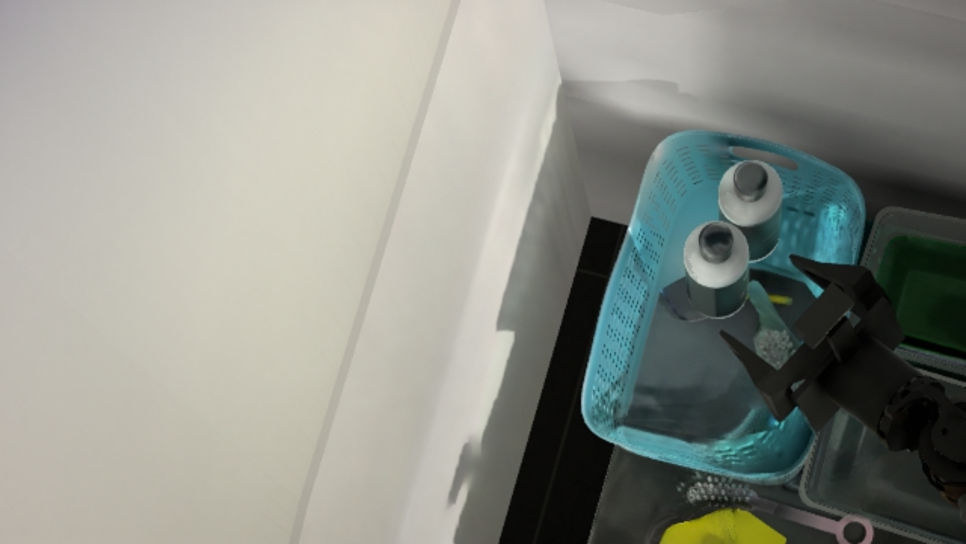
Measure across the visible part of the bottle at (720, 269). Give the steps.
Actual size: about 5.0 cm
Opposite edges: (685, 269), (748, 269)
Size in the image = 748 - 685 = 63 px
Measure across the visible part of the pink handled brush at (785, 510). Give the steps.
Actual size: about 12.9 cm
Opposite edges: (691, 485), (845, 526)
Size in the image = sqrt((845 - 691)^2 + (526 - 485)^2) = 159 px
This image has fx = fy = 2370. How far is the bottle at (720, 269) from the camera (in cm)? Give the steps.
Distance from the camera = focal length * actual size / size in the image = 2370 * 5.0 / 63 = 188.1 cm
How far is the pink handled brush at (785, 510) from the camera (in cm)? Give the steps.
Distance from the camera = focal length * actual size / size in the image = 2370 * 12.9 / 159 = 192.3 cm
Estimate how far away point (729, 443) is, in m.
1.955
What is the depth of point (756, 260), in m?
1.983
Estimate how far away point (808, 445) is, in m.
1.861
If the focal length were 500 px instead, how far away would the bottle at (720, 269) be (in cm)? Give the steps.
Distance from the camera = focal length * actual size / size in the image = 500 * 5.0 / 63 = 39.7 cm
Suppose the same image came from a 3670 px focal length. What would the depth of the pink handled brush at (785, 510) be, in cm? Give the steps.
Distance from the camera = focal length * actual size / size in the image = 3670 * 12.9 / 159 = 297.8 cm
